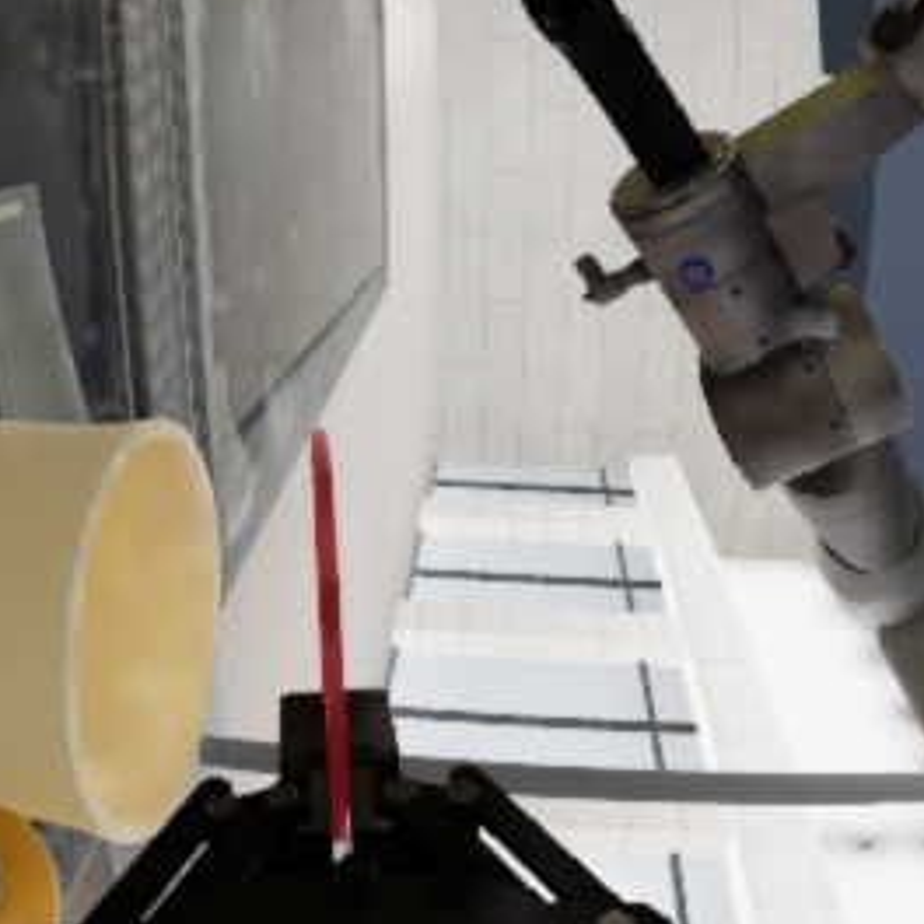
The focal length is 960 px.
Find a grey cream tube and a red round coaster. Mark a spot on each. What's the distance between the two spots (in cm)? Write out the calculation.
Grey cream tube: pixel (22, 274), depth ≈ 27.9 cm
Red round coaster: pixel (341, 810), depth ≈ 17.0 cm
Offset across the image ≈ 15.8 cm
Depth offset = 27.9 - 17.0 = 10.9 cm
Distance = sqrt(offset across the image^2 + depth offset^2) = sqrt(15.8^2 + 10.9^2) = 19.2 cm
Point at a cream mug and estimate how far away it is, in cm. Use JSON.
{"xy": [54, 652], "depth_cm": 16.0}
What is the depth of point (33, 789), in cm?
17.1
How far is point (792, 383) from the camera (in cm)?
35.5
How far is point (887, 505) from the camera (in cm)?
42.3
